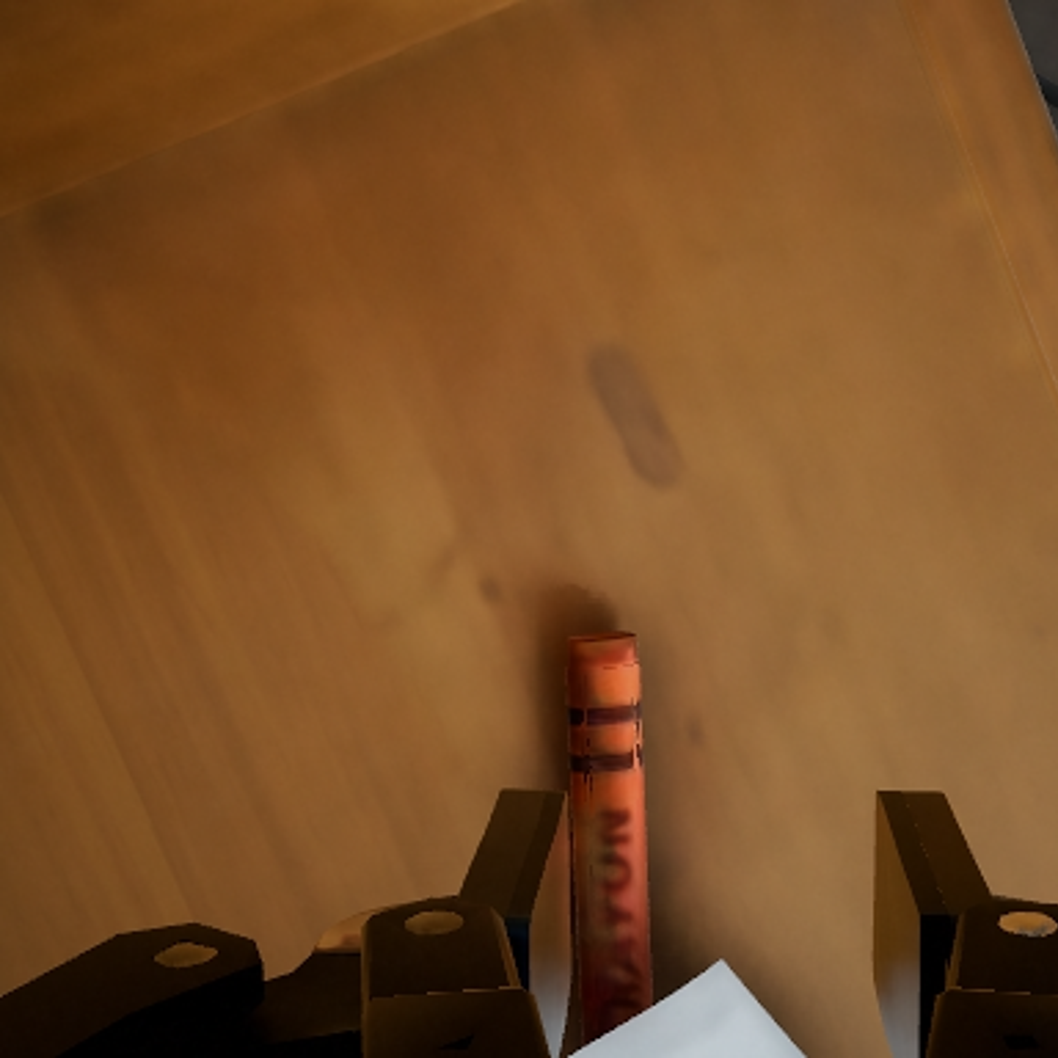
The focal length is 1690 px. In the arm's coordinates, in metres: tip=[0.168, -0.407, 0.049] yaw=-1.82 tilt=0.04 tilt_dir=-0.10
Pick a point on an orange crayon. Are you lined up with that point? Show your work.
Orange crayon: at (602, 717)
Going straight down, the gripper lands at: (721, 761)
Gap right in the picture ~ -0.016 m
Gap up in the picture ~ 0.007 m
Picture right, in the arm's axes = (cos(yaw), sin(yaw)) = (cos(-1.82), sin(-1.82)) = (-0.247, -0.969)
Picture up, in the arm's axes = (-sin(yaw), cos(yaw)) = (0.969, -0.247)
Move = gap right * picture right + gap up * picture up = -0.016 * (-0.247, -0.969) + 0.007 * (0.969, -0.247) = (0.011, 0.014) m
Target = tip + move = (0.168, -0.407) + (0.011, 0.014) = (0.179, -0.393) m
Distance to move = sqrt(0.011**2 + 0.014**2) = 0.018 m
Lined up (within 0.02 m)? 0.018 < 0.02, so yes
